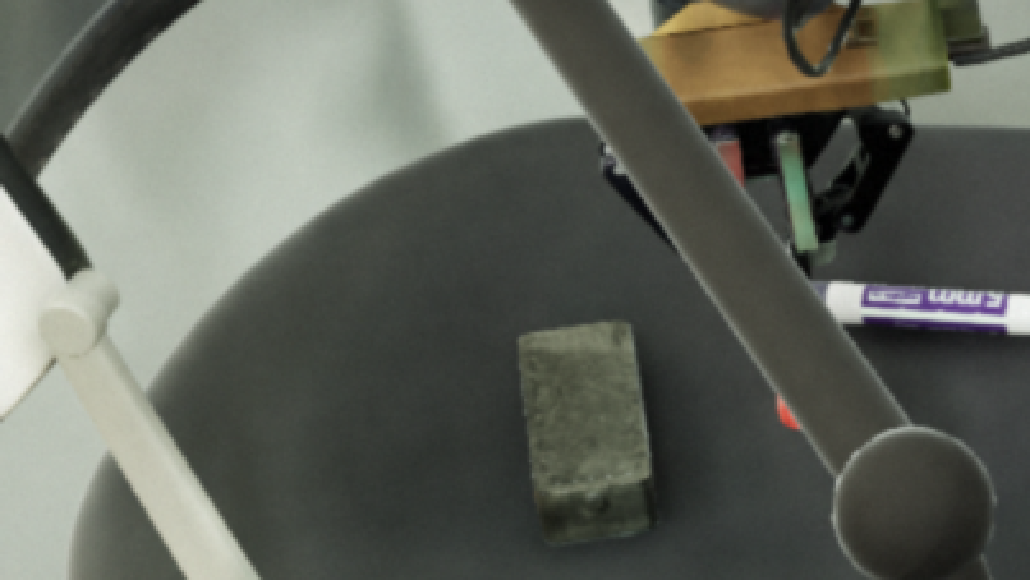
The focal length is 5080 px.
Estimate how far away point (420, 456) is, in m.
2.200
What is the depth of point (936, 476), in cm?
146.1
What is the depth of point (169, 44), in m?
2.502
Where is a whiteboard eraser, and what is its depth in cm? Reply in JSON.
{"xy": [596, 361], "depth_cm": 220.1}
